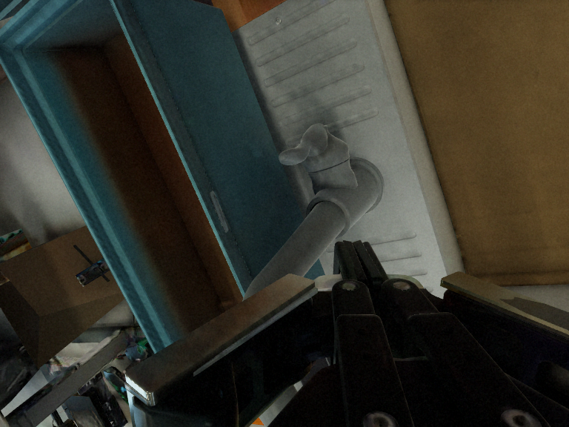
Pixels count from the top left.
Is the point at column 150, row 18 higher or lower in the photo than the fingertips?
higher
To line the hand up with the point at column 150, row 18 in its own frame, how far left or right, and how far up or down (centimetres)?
left 10.0 centimetres, then up 10.4 centimetres
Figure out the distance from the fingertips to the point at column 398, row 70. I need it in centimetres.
around 25.3 centimetres
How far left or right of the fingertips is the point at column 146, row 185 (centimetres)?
left 12.7 centimetres
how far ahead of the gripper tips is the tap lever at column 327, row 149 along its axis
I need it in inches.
around 5.0 inches
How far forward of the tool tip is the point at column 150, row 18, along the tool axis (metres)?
around 0.083 metres
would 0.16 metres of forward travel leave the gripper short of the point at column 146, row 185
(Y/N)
N
